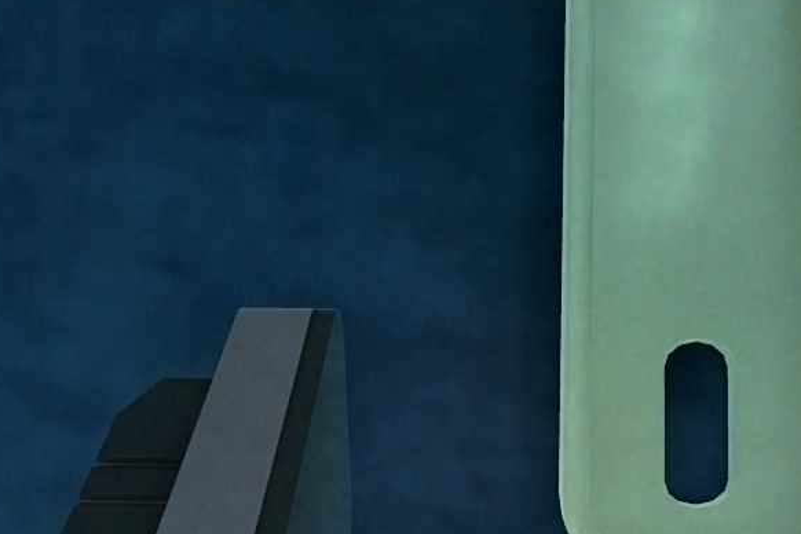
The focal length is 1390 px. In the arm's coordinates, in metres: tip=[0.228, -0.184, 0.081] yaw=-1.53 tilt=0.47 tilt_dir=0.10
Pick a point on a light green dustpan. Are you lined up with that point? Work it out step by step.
Light green dustpan: at (724, 231)
Going straight down, the gripper lands at: (604, 441)
Offset right in the image: about 0.011 m
Offset up in the image: about 0.018 m
Image right, in the arm's axes = (cos(yaw), sin(yaw)) = (cos(-1.53), sin(-1.53)) = (0.041, -0.999)
Image up, in the arm's axes = (-sin(yaw), cos(yaw)) = (0.999, 0.041)
Move = offset right * image right + offset up * image up = 0.011 * (0.041, -0.999) + 0.018 * (0.999, 0.041) = (0.018, -0.010) m
Target = tip + move = (0.228, -0.184) + (0.018, -0.010) = (0.246, -0.194) m
Length of the move = sqrt(0.018^2 + (-0.010)^2) = 0.021 m
Lined up (within 0.02 m)? 0.021 >= 0.02, so no
